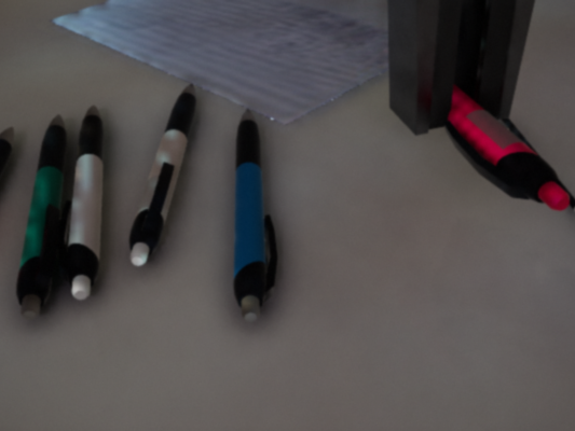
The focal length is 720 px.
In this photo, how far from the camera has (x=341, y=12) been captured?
44.3 cm

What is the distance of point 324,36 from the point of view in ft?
1.358

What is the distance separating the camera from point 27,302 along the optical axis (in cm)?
23.1

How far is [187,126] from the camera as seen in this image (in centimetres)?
32.1

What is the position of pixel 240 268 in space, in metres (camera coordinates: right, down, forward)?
(-0.016, 0.018, 0.237)

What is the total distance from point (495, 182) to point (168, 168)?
0.439 ft

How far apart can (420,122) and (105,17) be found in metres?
0.292

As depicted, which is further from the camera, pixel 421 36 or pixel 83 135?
pixel 83 135

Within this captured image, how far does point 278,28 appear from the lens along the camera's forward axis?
426 millimetres

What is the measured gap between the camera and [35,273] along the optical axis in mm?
239

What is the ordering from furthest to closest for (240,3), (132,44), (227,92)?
(240,3) → (132,44) → (227,92)

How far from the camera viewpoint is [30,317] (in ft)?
0.756

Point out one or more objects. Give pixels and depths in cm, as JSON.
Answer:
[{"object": "green pen", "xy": [44, 194], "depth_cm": 27.7}, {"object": "blue pen", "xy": [254, 284], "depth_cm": 23.0}, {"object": "white pen", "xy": [92, 146], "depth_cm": 30.6}]

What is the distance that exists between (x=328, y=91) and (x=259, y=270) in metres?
0.148

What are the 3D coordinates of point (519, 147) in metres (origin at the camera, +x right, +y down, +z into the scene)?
(0.066, -0.019, 0.203)

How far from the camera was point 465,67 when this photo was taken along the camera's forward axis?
23.8 cm

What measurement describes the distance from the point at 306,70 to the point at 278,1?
0.107 m

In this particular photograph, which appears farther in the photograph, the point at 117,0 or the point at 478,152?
the point at 117,0
